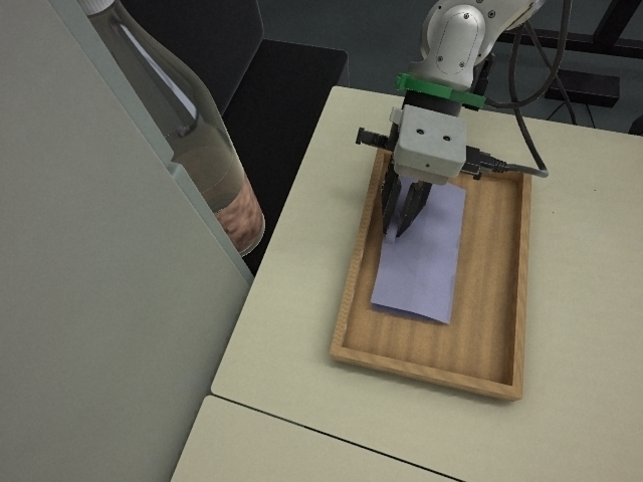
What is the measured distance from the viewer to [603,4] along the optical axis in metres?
1.658

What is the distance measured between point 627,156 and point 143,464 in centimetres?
55.3

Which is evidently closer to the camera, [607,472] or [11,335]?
[11,335]

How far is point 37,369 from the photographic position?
0.652 feet

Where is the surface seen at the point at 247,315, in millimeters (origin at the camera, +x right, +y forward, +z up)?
(-73, 415, -74)

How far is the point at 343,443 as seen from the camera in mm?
358

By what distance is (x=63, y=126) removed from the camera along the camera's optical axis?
0.594 ft

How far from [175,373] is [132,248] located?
13.3cm

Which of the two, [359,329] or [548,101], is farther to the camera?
[548,101]

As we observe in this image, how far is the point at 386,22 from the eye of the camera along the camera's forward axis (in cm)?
172.4

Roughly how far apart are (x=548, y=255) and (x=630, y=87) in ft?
4.792

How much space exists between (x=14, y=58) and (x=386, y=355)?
33.0cm

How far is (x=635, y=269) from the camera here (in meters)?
0.401

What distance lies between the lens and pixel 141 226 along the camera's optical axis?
24.8cm

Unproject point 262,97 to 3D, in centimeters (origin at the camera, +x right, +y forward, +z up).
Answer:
(-8.4, 60.2, 20.5)

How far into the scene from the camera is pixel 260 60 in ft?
2.086

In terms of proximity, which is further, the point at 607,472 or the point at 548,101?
the point at 548,101
